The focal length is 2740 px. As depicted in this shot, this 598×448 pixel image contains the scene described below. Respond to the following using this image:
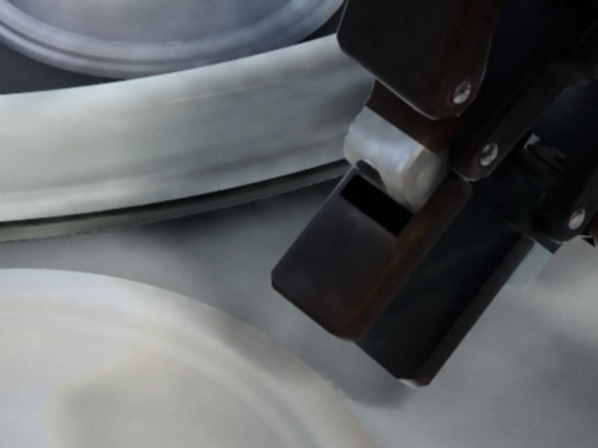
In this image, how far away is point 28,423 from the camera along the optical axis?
540 mm

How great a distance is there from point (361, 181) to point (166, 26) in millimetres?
84

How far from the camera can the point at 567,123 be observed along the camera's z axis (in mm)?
531

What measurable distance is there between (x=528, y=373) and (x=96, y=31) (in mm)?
121

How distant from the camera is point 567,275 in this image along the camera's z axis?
57.4 centimetres

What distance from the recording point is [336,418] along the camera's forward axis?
52.3 cm

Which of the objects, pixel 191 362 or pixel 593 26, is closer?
pixel 593 26

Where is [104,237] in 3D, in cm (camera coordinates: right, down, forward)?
(-4.2, 0.3, 58.3)

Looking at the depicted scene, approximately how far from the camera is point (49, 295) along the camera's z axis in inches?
21.62

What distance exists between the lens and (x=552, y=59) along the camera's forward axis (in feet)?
1.633

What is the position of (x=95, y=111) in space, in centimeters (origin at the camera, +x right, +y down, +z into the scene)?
(-4.2, -2.3, 56.3)

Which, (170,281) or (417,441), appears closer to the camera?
(417,441)

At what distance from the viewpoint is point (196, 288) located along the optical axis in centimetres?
57.1

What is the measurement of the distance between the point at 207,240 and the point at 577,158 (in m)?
0.093

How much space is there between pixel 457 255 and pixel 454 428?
0.035 m

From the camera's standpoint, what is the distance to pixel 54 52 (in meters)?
0.590

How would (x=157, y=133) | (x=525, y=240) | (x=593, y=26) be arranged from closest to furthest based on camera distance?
(x=593, y=26) < (x=525, y=240) < (x=157, y=133)

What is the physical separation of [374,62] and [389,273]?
4.1cm

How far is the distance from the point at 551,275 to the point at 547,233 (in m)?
0.044

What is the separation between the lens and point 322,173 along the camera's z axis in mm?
592

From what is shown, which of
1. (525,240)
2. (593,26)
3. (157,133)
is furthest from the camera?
(157,133)

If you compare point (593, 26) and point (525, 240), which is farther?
point (525, 240)

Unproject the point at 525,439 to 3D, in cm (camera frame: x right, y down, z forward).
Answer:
(4.4, 4.2, 53.8)
